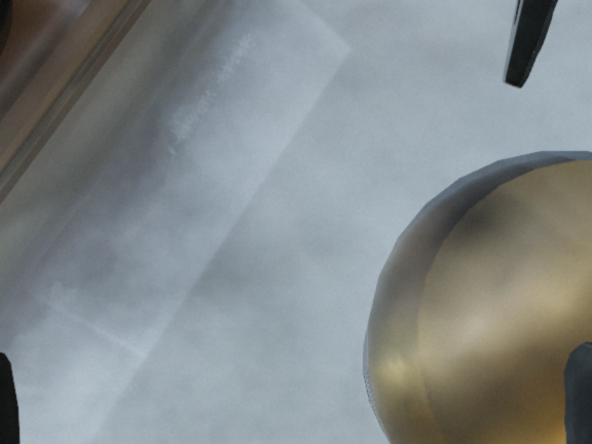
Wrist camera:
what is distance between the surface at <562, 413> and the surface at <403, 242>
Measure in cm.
Looks like 7.9 cm.
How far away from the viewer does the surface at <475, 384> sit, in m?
0.178 m.
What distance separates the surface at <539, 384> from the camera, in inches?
Around 6.5 in.
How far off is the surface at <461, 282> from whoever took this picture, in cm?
Depth: 18.7 cm.
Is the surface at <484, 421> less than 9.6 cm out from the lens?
No.
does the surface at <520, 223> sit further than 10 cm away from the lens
Yes.
